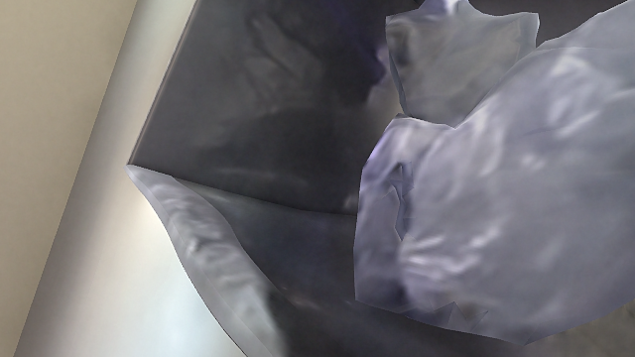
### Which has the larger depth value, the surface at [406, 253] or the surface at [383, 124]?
the surface at [383, 124]

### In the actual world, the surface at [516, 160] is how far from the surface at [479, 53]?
3.3 inches

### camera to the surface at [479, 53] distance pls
11.4 inches

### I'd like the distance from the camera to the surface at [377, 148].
11.9 inches

